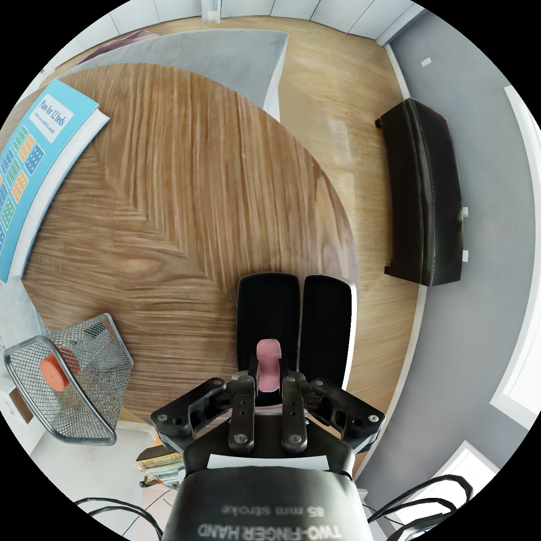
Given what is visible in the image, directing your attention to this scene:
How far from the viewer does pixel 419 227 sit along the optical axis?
1.022 m

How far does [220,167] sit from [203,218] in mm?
56

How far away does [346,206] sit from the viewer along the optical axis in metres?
1.260

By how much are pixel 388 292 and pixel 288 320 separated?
152.3 cm

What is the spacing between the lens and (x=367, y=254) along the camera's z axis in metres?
1.348

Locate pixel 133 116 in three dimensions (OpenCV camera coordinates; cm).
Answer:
(-15.6, -17.5, 15.7)

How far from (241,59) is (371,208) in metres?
1.199

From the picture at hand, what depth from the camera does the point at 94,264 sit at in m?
0.168

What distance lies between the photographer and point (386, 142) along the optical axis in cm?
113.9

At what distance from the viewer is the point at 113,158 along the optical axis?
0.159 meters

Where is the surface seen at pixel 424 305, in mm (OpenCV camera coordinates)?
(1329, 301, 1456)

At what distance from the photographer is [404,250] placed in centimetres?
117.3

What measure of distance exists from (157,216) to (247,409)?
183 mm

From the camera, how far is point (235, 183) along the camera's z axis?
19.6cm

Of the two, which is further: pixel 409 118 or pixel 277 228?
pixel 409 118

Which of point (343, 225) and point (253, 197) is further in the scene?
point (343, 225)
